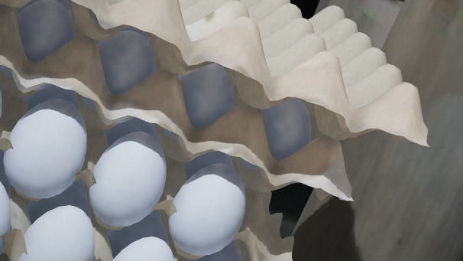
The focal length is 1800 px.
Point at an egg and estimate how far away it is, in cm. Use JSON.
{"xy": [48, 152], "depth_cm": 97.1}
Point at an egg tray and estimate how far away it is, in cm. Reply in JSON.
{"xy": [322, 44], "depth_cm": 102.0}
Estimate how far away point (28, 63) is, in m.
0.98
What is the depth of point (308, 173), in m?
1.00
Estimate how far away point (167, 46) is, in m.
0.98
